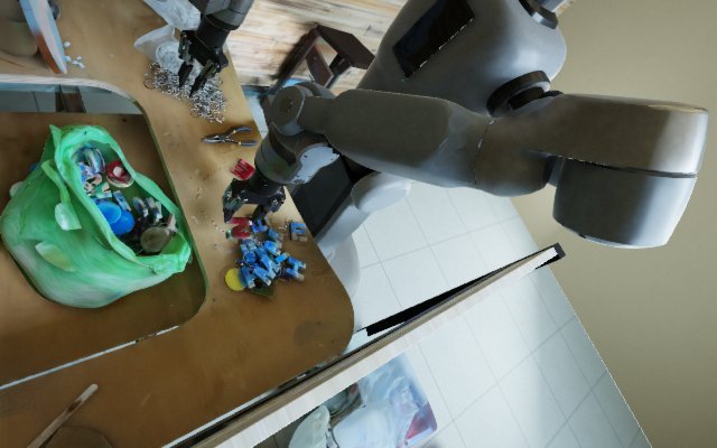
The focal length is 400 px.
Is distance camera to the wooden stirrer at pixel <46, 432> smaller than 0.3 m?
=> no
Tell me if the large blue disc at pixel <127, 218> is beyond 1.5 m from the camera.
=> no
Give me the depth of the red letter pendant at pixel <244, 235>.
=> 0.741 m
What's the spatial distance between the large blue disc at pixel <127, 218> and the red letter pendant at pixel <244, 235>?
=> 0.215 m
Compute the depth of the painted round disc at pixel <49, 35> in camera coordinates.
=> 0.679 m
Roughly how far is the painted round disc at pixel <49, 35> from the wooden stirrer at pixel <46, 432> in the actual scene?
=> 0.629 m
